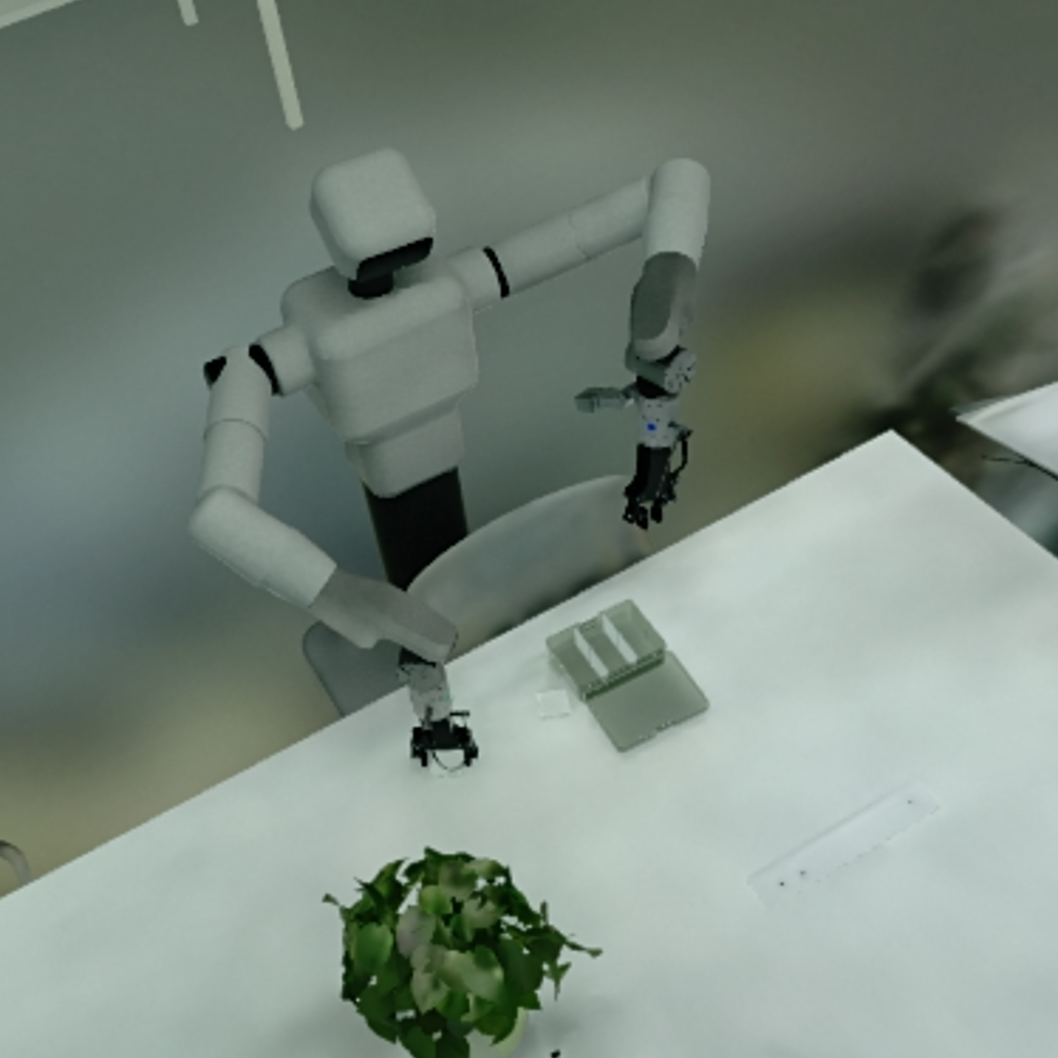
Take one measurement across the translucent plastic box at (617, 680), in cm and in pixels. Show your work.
True span ≈ 16.5 cm
Endpoints: (585, 705), (667, 644)
Span in the image = sqrt((667 - 585)^2 + (705 - 644)^2) = 102 px
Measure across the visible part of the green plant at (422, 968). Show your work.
True span ≈ 24.6 cm
Endpoints: (370, 1028), (509, 871)
Span in the image = sqrt((509 - 370)^2 + (1028 - 871)^2) = 210 px
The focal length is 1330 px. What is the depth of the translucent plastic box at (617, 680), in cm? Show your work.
Depth = focal length * true span / span in the image = 1330 * 16.5 / 102 = 215.1 cm
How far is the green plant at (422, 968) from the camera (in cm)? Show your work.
Depth = focal length * true span / span in the image = 1330 * 24.6 / 210 = 155.8 cm
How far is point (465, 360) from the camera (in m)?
2.06
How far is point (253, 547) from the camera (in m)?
1.75
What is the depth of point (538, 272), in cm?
204.6
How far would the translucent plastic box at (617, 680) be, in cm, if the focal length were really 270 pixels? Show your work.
Depth = focal length * true span / span in the image = 270 * 16.5 / 102 = 43.7 cm
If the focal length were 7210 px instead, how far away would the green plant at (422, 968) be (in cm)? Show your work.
Depth = focal length * true span / span in the image = 7210 * 24.6 / 210 = 844.6 cm
